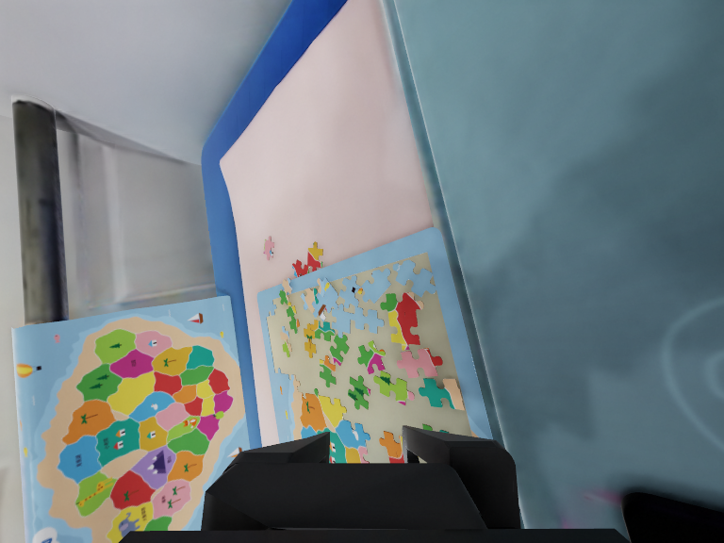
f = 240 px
Straight-line distance, the map puzzle board at (442,323) to the metal rail at (50,279): 53.1 centimeters.
Measured from the camera, the closer of pixel (670,367) and the map puzzle board at (442,323) is pixel (670,367).
Taking the metal rail at (50,279) as the reference, pixel (205,116) is farther away by 9.5 centimeters.
Between pixel (581,491) and pixel (303,383), the one more in the foreground is pixel (581,491).
The distance from the camera to pixel (644,486) is 10.4 centimeters.
Between pixel (661,424) and pixel (568,464), the one lying at greater depth is pixel (568,464).
